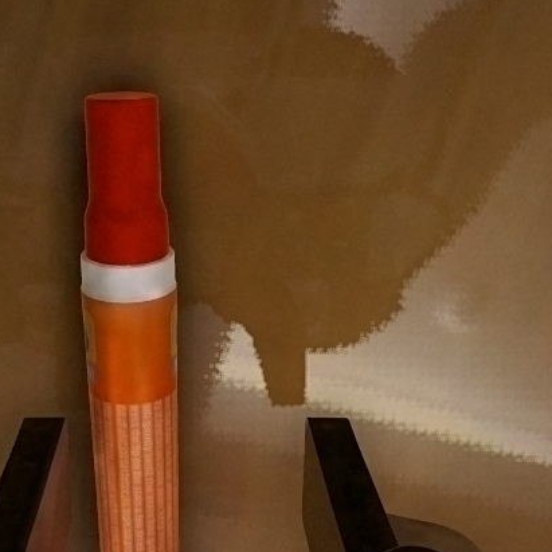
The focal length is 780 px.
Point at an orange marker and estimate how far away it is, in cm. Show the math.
Position in the image: (125, 468)
Endpoints: (94, 452), (177, 451)
Size in the image = sqrt((177 - 94)^2 + (452 - 451)^2) = 83 px
Real size ≈ 1.6 cm
Distance from the camera = focal length * real size / size in the image = 780 * 1.6 / 83 = 15.0 cm
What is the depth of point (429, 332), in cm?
15.4
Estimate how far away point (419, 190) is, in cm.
14.5
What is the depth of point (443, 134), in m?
0.142
